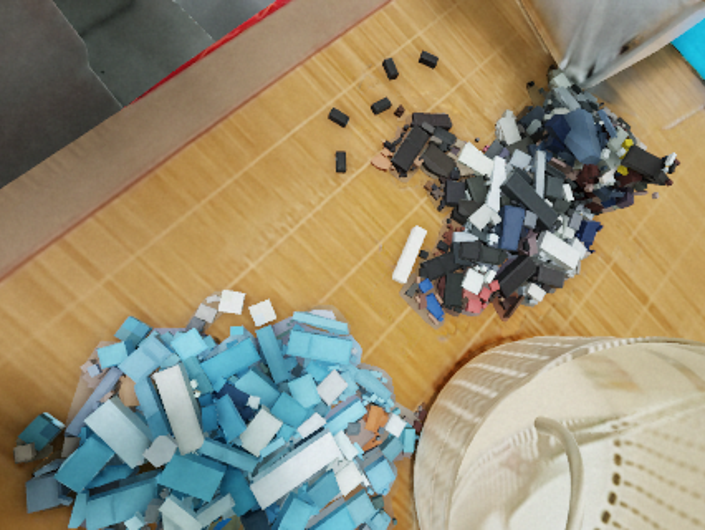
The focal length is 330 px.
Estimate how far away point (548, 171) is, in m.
0.29
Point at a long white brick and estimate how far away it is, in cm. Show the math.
Pixel: (414, 236)
Endpoints: (398, 281), (420, 228)
Apparent size = sqrt((420 - 398)**2 + (281 - 228)**2) = 57 px
Physical size ~ 4.9 cm
Depth = focal length * physical size / apparent size = 330 * 4.9 / 57 = 28.4 cm
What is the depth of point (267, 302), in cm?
24.1
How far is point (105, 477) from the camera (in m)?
0.20
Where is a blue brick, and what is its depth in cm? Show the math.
Pixel: (199, 481)
Endpoints: (167, 465), (218, 484)
Apparent size = sqrt((218 - 167)**2 + (484 - 465)**2) = 54 px
Physical size ~ 3.2 cm
Depth = focal length * physical size / apparent size = 330 * 3.2 / 54 = 19.6 cm
